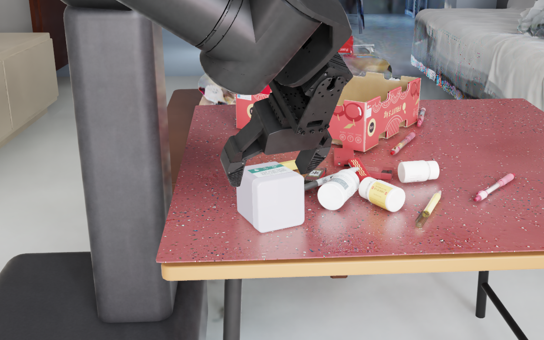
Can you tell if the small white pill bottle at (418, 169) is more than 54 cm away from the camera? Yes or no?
yes
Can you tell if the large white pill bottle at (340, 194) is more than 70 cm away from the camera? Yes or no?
yes
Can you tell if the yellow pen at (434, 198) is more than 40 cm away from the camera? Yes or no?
yes
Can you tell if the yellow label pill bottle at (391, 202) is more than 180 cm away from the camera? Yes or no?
no
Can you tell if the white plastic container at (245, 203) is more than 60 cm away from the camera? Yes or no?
yes
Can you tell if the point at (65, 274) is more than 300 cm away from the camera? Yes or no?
no
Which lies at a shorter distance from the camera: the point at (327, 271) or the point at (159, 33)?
the point at (327, 271)
